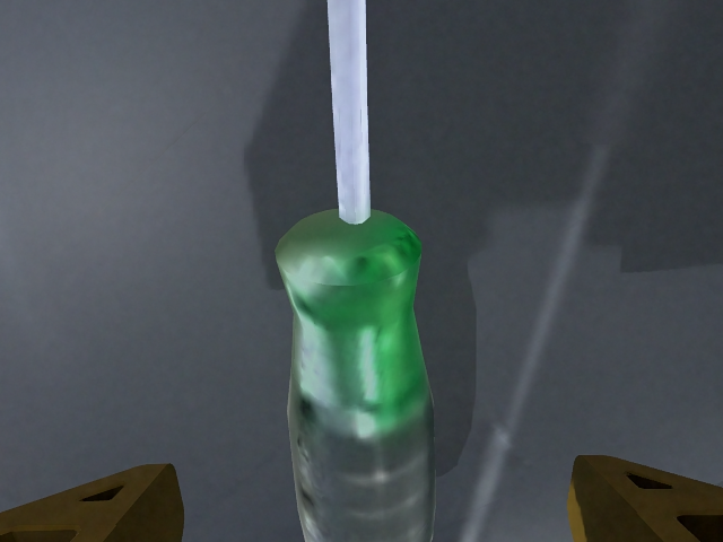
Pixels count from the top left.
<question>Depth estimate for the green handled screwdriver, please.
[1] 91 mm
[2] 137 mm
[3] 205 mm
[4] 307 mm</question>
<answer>[1] 91 mm</answer>
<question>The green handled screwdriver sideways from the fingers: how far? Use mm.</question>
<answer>5 mm left.</answer>
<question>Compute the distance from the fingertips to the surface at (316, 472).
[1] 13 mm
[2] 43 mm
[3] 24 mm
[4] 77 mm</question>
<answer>[3] 24 mm</answer>
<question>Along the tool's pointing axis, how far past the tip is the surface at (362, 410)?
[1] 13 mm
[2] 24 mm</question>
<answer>[1] 13 mm</answer>
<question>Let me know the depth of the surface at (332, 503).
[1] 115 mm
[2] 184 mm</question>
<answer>[1] 115 mm</answer>
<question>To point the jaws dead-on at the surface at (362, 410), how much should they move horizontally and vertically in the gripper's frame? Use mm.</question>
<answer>2 mm left; 3 mm up.</answer>
